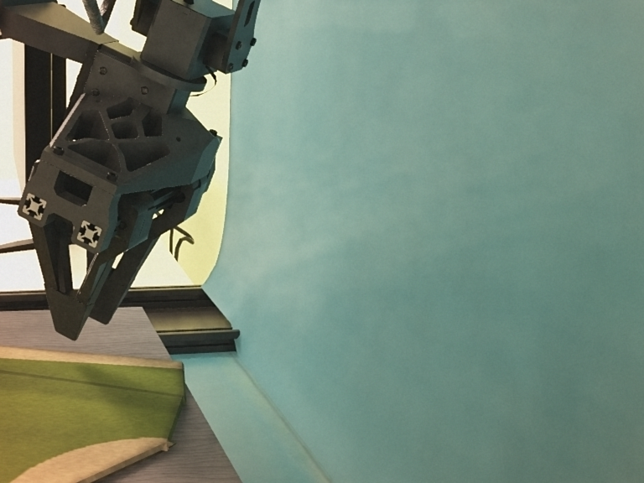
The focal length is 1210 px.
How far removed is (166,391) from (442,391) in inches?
6.22

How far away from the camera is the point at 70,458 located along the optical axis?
51.0cm

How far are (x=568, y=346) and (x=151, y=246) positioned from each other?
0.253 metres

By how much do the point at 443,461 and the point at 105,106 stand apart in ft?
0.861

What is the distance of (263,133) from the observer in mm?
1060

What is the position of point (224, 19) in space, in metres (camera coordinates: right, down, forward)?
(-0.050, -0.113, 0.615)

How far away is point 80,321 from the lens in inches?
24.93

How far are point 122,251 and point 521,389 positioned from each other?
0.205 metres

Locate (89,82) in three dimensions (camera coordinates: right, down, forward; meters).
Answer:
(-0.119, -0.081, 0.614)

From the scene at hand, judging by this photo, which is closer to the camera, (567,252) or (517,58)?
(567,252)

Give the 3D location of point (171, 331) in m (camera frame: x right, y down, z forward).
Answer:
(-0.133, 0.080, 1.065)

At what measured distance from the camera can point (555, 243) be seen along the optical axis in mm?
542

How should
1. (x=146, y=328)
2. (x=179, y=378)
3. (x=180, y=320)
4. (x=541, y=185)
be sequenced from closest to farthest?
(x=541, y=185) < (x=179, y=378) < (x=146, y=328) < (x=180, y=320)

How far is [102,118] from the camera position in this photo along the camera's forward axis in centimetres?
59.7

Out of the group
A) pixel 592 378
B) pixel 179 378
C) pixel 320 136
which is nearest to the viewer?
pixel 592 378

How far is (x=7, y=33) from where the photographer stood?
0.604 metres

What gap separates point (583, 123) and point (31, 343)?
34.8 centimetres

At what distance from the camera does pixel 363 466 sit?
757 mm

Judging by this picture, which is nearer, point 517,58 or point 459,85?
point 517,58

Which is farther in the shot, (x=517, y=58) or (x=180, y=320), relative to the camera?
(x=180, y=320)

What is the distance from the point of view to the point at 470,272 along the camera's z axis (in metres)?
0.632

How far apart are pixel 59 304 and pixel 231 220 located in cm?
56.1

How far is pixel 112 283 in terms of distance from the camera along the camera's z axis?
0.675m
